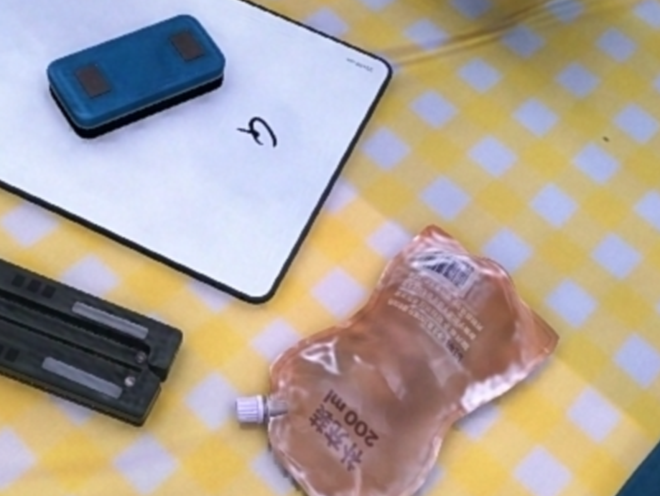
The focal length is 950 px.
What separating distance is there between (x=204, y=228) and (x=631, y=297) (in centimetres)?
28.5

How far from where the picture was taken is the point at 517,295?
0.599 metres

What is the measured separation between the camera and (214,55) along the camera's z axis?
653 millimetres

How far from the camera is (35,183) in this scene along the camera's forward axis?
60.2cm

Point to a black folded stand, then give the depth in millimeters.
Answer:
[127, 381], 532 millimeters

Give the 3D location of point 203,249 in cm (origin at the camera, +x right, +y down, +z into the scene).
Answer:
(-8.0, 0.1, 59.7)

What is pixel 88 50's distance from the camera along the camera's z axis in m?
0.636

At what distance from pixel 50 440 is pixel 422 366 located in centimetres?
21.8

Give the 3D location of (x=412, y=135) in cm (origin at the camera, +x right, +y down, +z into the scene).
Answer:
(5.8, -7.9, 67.9)

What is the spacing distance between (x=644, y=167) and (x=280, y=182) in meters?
0.268

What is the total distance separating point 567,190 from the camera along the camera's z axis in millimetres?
676

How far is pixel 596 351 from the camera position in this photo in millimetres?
611

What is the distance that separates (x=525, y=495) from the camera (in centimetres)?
55.2

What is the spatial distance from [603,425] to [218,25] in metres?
0.384

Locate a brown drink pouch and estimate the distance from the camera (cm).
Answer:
(343, 447), 53.1 cm

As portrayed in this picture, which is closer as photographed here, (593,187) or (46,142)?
(46,142)

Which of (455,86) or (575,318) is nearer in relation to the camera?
(575,318)

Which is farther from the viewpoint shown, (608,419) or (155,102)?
(155,102)

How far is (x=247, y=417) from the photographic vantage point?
1.753 ft
